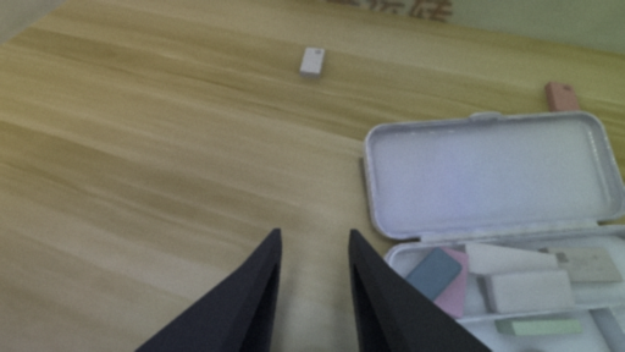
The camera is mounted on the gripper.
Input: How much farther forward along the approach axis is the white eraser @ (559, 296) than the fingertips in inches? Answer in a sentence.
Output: The gripper's remaining advance to be level with the white eraser @ (559, 296) is 0.5 inches.
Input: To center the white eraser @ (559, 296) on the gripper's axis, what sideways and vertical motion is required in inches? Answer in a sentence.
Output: Depth aside, aligning with the white eraser @ (559, 296) needs a move of 6.2 inches to the right and 2.4 inches down.
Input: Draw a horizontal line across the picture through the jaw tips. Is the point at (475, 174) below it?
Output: No.
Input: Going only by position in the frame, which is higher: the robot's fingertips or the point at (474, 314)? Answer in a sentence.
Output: The robot's fingertips are higher in the frame.
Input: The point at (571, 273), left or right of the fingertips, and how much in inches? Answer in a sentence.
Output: The left/right displacement of the point at (571, 273) relative to the tool tip is 7.1 inches to the right.
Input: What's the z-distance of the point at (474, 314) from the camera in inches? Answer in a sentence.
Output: The image puts the point at (474, 314) at a depth of 6.4 inches.
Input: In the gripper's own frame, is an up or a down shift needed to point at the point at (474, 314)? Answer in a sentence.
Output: To aim directly at the point at (474, 314), the end effector must shift, in its own frame, down.
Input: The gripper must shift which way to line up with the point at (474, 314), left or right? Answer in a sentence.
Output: Relative to the end effector, the point at (474, 314) falls on the right.
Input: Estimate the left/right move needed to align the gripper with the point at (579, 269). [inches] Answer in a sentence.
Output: Compared with the fingertips, the point at (579, 269) sits off to the side by 7.4 inches to the right.
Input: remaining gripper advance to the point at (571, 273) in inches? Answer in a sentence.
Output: In the gripper's forward direction, the gap from the tips to the point at (571, 273) measures 1.2 inches.
